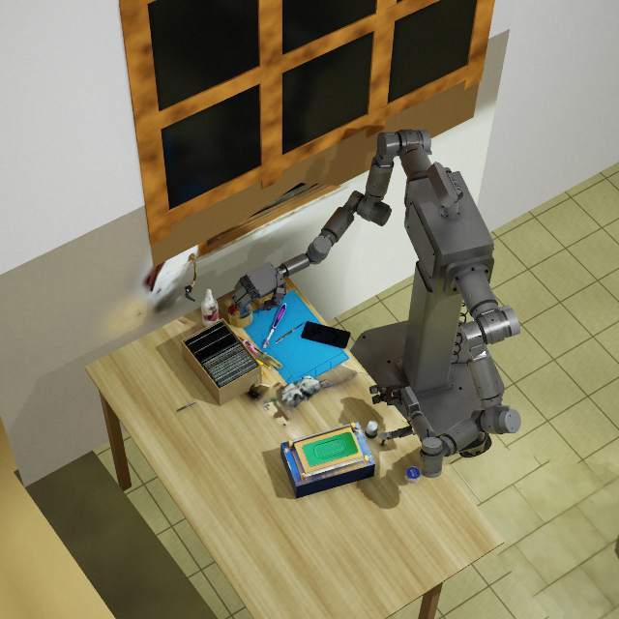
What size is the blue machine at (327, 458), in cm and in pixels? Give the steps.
Actual size: about 27.2 cm
Edge pixels: (286, 471), (368, 447)
Size in pixels = sqrt((368 - 286)^2 + (471 - 447)^2) = 85 px
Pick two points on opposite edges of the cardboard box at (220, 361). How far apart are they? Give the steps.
Actual size: about 19.2 cm
Edge pixels: (198, 379), (244, 344)
Size in pixels = sqrt((244 - 198)^2 + (379 - 344)^2) = 58 px
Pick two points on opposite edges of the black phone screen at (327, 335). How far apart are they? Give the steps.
Actual size: about 15.9 cm
Edge pixels: (303, 329), (348, 340)
Size in pixels = sqrt((348 - 303)^2 + (340 - 329)^2) = 46 px
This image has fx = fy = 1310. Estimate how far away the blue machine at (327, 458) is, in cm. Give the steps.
Distance from the camera = focal length * actual size / size in pixels = 1310 * 27.2 / 85 = 419.2 cm
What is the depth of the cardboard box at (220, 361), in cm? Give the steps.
Distance from the camera = focal length * actual size / size in pixels = 1310 * 19.2 / 58 = 433.7 cm
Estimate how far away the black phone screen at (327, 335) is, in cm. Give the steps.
Distance from the camera = focal length * actual size / size in pixels = 1310 * 15.9 / 46 = 452.8 cm
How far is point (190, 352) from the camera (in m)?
4.35
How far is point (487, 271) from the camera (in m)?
4.08
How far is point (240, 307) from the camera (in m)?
4.45
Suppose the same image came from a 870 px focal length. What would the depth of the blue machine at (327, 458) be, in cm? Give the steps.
Distance from the camera = focal length * actual size / size in pixels = 870 * 27.2 / 85 = 278.4 cm
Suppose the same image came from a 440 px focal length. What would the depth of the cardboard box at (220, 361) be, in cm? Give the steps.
Distance from the camera = focal length * actual size / size in pixels = 440 * 19.2 / 58 = 145.7 cm
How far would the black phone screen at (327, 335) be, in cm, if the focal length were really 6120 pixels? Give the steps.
Distance from the camera = focal length * actual size / size in pixels = 6120 * 15.9 / 46 = 2115.4 cm
